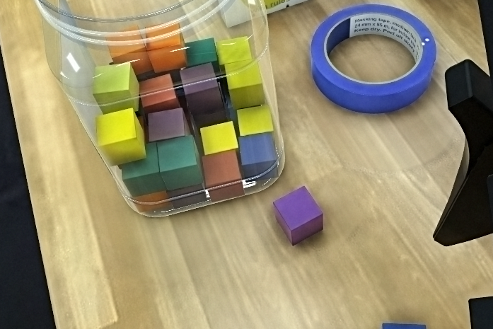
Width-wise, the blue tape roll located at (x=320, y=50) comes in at 99 mm.
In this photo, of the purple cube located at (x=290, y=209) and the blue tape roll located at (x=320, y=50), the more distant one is the blue tape roll.
